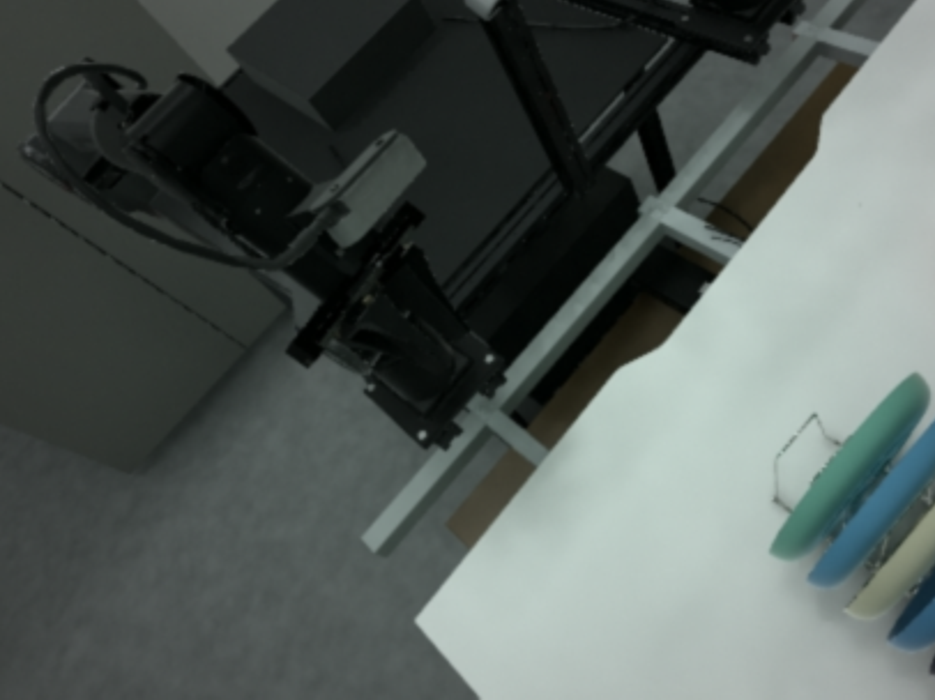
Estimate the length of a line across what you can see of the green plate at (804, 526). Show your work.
Real size ≈ 18.2 cm
Opposite edges: (782, 559), (925, 380)
Size in pixels = √((925 - 782)² + (559 - 380)²) = 229 px
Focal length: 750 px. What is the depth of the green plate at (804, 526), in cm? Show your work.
Depth = focal length × real size / size in pixels = 750 × 18.2 / 229 = 59.6 cm
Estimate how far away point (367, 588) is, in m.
1.671
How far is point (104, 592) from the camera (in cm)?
190.7
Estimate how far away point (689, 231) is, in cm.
95.6
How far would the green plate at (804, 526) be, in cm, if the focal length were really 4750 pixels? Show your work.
Depth = focal length × real size / size in pixels = 4750 × 18.2 / 229 = 377.5 cm
